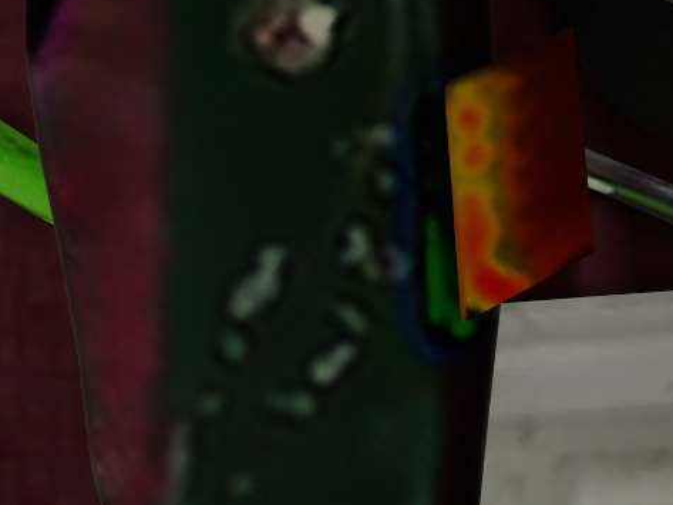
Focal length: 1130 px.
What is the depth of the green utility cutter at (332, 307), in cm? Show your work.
Actual span ~ 4.7 cm
Endpoints: (74, 333), (527, 288)
Span in the image = sqrt((527 - 74)**2 + (333 - 288)**2) = 455 px
Distance from the camera = focal length * actual span / span in the image = 1130 * 4.7 / 455 = 11.7 cm
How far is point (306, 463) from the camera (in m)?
0.114
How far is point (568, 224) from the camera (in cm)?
11.3
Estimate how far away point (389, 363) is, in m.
0.115
